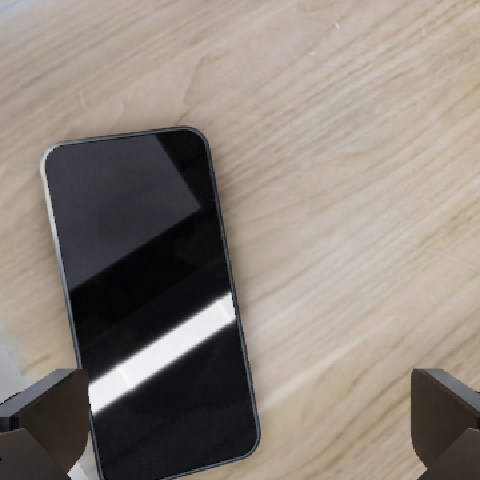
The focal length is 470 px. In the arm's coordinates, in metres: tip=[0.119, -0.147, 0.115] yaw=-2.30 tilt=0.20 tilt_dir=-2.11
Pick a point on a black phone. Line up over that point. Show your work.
Black phone: at (139, 347)
Going straight down, the gripper lands at: (210, 339)
Offset right in the picture ≈ -0.033 m
Offset up in the picture ≈ -0.002 m
Picture right, in the arm's axes = (cos(yaw), sin(yaw)) = (cos(-2.30), sin(-2.30)) = (-0.666, -0.746)
Picture up, in the arm's axes = (-sin(yaw), cos(yaw)) = (0.746, -0.666)
Move = offset right × picture right + offset up × picture up = -0.033 × (-0.666, -0.746) + (-0.002) × (0.746, -0.666) = (0.020, 0.026) m
New position = tip + move = (0.119, -0.147) + (0.020, 0.026) = (0.139, -0.121) m
Length of the move = √(0.020² + 0.026²) = 0.033 m
Lined up before the move (within 0.02 m)? 0.033 ≥ 0.02, so no
